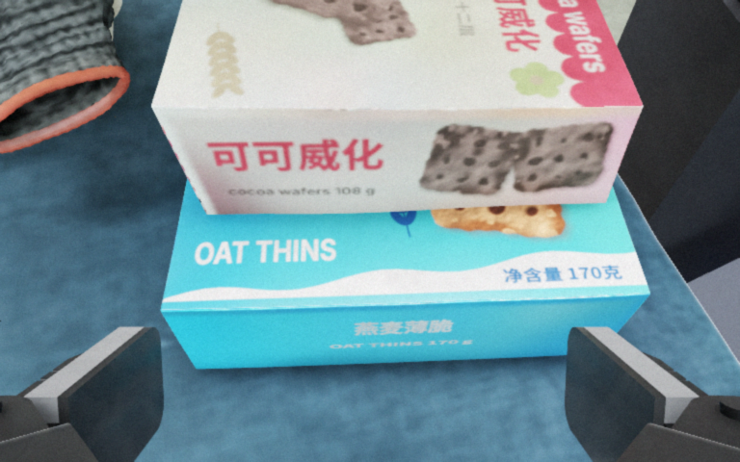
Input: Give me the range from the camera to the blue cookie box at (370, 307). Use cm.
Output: 19.1
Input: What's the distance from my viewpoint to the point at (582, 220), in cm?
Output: 21.0
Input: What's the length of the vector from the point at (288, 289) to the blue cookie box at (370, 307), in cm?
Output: 2.8
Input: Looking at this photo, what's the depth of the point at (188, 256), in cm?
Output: 20.0
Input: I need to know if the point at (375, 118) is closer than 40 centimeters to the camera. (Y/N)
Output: Y.
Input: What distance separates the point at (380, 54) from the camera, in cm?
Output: 19.2
